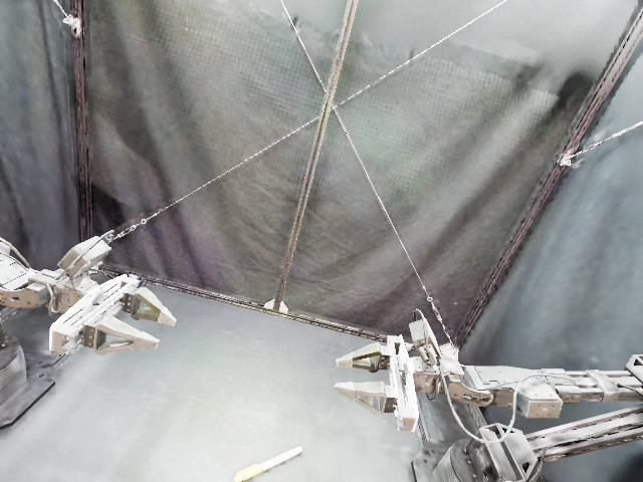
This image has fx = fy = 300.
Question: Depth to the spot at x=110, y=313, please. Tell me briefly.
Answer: Looks like 47.2 cm.

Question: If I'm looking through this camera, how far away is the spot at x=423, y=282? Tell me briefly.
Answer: Around 91.8 cm.

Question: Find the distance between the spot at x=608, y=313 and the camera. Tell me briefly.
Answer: About 58.4 cm from the camera.

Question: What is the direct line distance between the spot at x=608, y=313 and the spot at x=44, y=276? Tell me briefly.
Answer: Best guess: 97.6 cm.

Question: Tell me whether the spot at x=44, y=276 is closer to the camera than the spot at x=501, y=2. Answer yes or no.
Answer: Yes

